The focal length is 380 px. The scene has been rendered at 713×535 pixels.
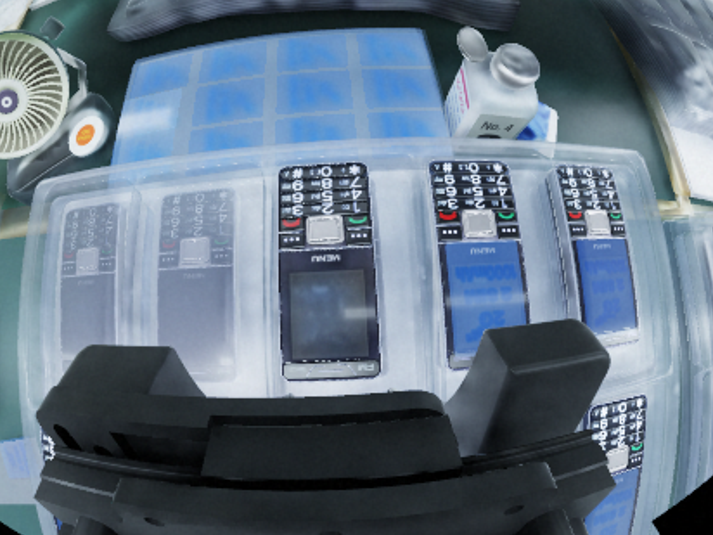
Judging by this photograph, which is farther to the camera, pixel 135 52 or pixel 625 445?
pixel 135 52

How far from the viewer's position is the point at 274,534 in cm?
3.2

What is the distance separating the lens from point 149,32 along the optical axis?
32.2cm

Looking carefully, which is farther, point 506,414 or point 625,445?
point 625,445

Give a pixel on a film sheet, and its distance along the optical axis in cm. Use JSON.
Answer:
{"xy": [14, 489], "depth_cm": 22.8}

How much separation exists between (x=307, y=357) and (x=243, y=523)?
15.4 centimetres

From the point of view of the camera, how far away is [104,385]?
4.5cm

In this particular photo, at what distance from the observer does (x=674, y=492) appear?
250 millimetres

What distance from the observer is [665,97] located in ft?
1.00

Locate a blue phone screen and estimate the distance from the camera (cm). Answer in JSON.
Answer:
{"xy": [495, 284], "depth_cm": 19.1}

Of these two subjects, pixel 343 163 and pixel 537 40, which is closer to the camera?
pixel 343 163

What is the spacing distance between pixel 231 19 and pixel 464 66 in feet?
0.88

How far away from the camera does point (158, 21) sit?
0.31 meters

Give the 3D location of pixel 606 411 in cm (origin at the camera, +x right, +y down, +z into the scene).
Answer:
(15.1, 8.6, 18.0)

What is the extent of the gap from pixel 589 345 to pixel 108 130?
381 mm

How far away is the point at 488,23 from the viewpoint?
1.099ft

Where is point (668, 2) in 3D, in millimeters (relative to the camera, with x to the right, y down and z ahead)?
(438, -362, 298)

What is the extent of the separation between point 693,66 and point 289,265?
1.542 ft

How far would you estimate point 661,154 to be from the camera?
1.068 ft
